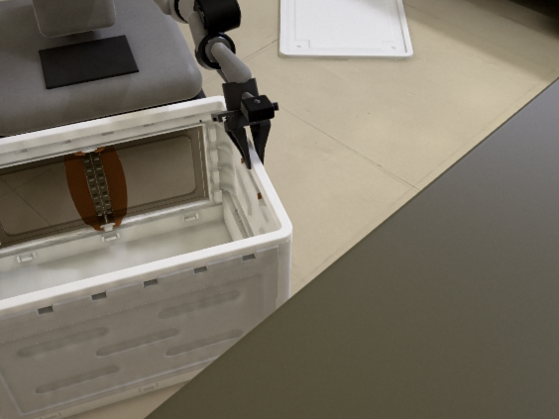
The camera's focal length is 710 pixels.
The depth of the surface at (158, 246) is 147.1 cm.
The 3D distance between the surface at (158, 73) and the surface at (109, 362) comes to 68.6 cm.
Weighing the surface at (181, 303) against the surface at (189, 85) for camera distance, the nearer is the surface at (181, 303).
